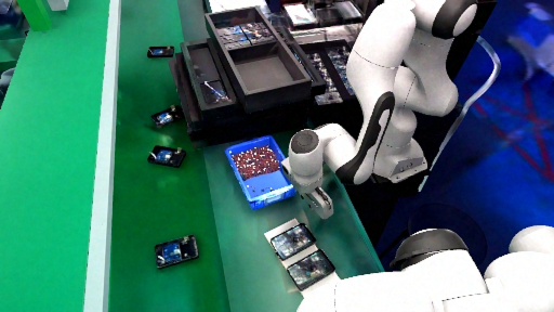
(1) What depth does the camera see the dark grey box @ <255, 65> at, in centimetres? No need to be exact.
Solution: 131
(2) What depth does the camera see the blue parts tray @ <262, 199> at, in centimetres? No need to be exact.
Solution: 112
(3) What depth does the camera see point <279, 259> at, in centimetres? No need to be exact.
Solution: 106
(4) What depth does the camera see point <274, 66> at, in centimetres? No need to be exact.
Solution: 131
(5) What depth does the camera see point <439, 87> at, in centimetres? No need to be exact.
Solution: 97
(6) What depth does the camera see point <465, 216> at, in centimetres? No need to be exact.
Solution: 151
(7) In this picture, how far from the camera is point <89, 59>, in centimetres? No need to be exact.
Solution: 87
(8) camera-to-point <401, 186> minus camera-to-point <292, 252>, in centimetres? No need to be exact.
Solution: 27
